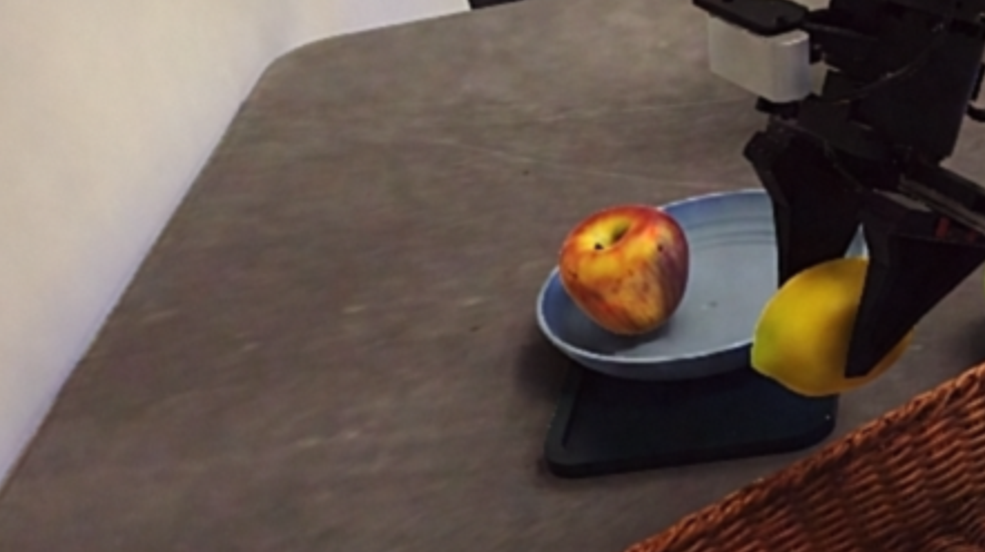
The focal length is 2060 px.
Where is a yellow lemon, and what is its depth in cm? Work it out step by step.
Location: (801, 359)
Endpoints: (788, 280), (861, 384)
Size in pixels = √((861 - 788)² + (384 - 280)²) = 127 px
Actual size ≈ 5.6 cm
Depth = focal length × actual size / size in pixels = 2060 × 5.6 / 127 = 90.8 cm
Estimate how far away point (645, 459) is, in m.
1.105
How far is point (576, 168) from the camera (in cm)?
146.1
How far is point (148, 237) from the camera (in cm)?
152.4
